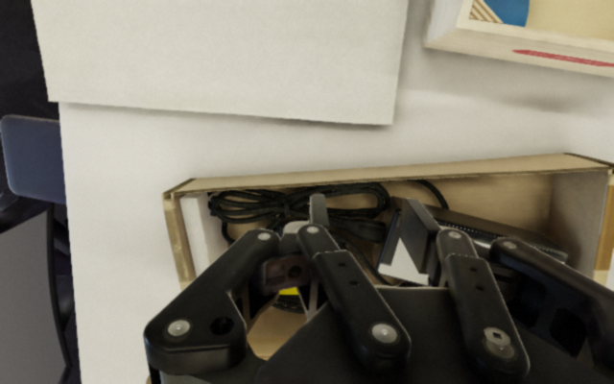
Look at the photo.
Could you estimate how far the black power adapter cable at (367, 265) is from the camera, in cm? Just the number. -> 21.3
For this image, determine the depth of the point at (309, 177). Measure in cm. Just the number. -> 20.9
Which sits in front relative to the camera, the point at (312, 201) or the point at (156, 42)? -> point at (312, 201)
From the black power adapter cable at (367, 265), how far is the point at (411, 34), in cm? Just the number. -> 14.8
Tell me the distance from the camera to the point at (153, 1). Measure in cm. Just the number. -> 19.6
